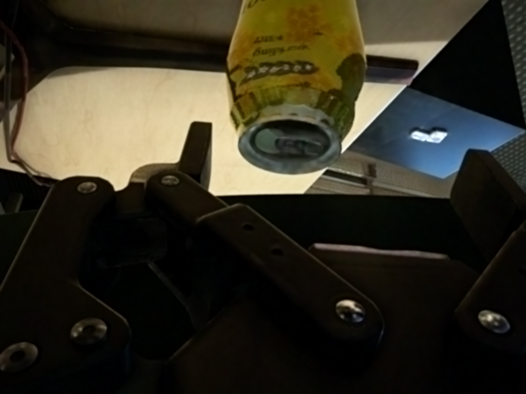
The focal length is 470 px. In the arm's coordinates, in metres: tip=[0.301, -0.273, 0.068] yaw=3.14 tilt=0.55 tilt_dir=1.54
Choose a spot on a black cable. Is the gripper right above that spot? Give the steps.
Black cable: pixel (8, 48)
Spot straight below the gripper: above the picture
Gap right in the picture: about -0.207 m
Gap up in the picture: about -0.121 m
Picture right, in the arm's axes = (cos(yaw), sin(yaw)) = (cos(3.14), sin(3.14)) = (-1.000, 0.002)
Picture up, in the arm's axes = (-sin(yaw), cos(yaw)) = (-0.002, -1.000)
Move = gap right * picture right + gap up * picture up = -0.207 * (-1.000, 0.002) + (-0.121) * (-0.002, -1.000) = (0.207, 0.121) m
New position = tip + move = (0.301, -0.273) + (0.207, 0.121) = (0.508, -0.152) m
Length of the move = sqrt(0.207^2 + 0.121^2) = 0.240 m
Lined up (within 0.02 m)? 0.240 >= 0.02, so no
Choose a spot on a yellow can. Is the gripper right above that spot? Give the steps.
Yellow can: pixel (286, 121)
Spot straight below the gripper: above the picture
Gap right in the picture: about -0.014 m
Gap up in the picture: about -0.043 m
Picture right, in the arm's axes = (cos(yaw), sin(yaw)) = (cos(3.14), sin(3.14)) = (-1.000, 0.002)
Picture up, in the arm's axes = (-sin(yaw), cos(yaw)) = (-0.002, -1.000)
Move = gap right * picture right + gap up * picture up = -0.014 * (-1.000, 0.002) + (-0.043) * (-0.002, -1.000) = (0.014, 0.043) m
New position = tip + move = (0.301, -0.273) + (0.014, 0.043) = (0.315, -0.230) m
Length of the move = sqrt(0.014^2 + 0.043^2) = 0.045 m
Lined up (within 0.02 m)? 0.045 >= 0.02, so no
